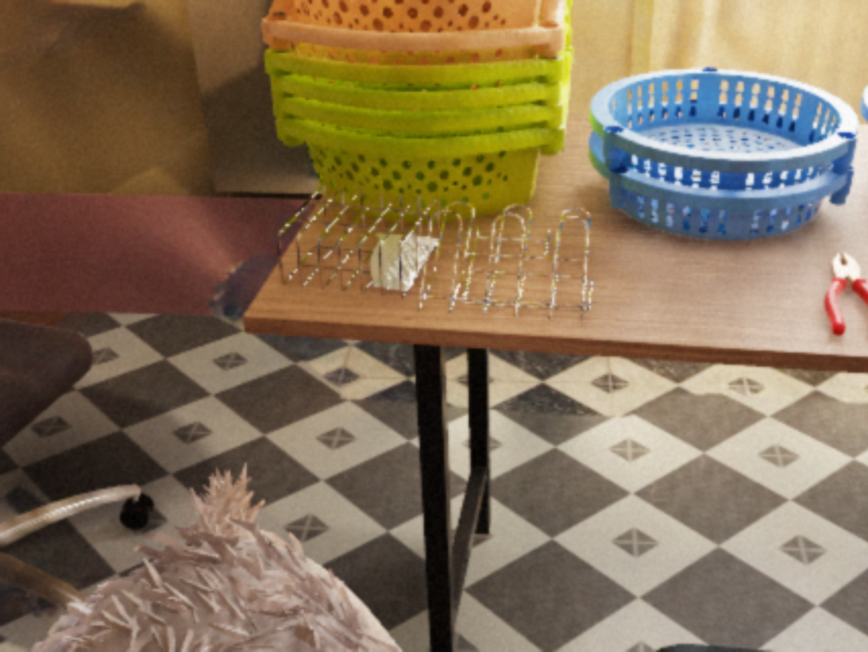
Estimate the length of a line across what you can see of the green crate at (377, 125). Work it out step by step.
Real size ≈ 31.1 cm
Edge pixels: (275, 115), (562, 122)
Size in the image = √((562 − 275)² + (122 − 115)²) = 287 px
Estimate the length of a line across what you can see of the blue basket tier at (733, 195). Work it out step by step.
Real size ≈ 23.6 cm
Edge pixels: (607, 179), (821, 207)
Size in the image = √((821 − 607)² + (207 − 179)²) = 216 px
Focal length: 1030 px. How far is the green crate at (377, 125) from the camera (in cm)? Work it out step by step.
Distance = focal length × real size / size in the image = 1030 × 31.1 / 287 = 111.6 cm
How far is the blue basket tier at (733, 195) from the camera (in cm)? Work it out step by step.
Distance = focal length × real size / size in the image = 1030 × 23.6 / 216 = 112.5 cm
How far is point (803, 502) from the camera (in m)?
1.828
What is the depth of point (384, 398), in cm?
208.7
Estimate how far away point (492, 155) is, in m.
1.100
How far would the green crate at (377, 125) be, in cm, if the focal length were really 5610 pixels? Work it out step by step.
Distance = focal length × real size / size in the image = 5610 × 31.1 / 287 = 607.9 cm
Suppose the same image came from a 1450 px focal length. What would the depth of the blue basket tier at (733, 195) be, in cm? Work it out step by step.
Distance = focal length × real size / size in the image = 1450 × 23.6 / 216 = 158.4 cm
